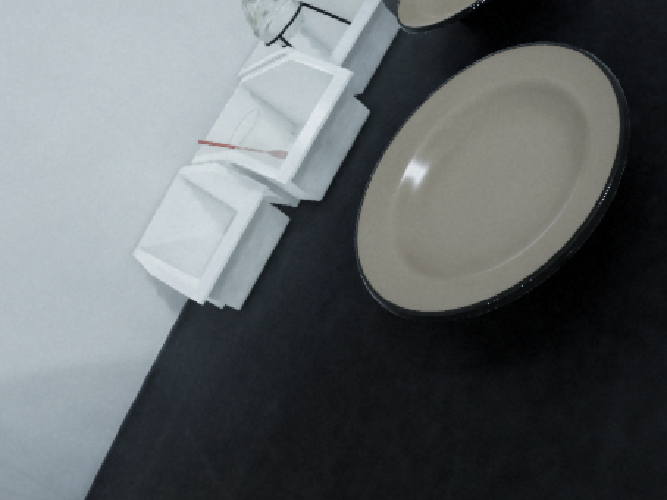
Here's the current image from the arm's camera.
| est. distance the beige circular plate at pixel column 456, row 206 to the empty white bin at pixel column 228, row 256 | 302 millimetres |
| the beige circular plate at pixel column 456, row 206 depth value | 375 millimetres |
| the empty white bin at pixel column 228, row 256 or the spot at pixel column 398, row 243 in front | the spot at pixel column 398, row 243 |
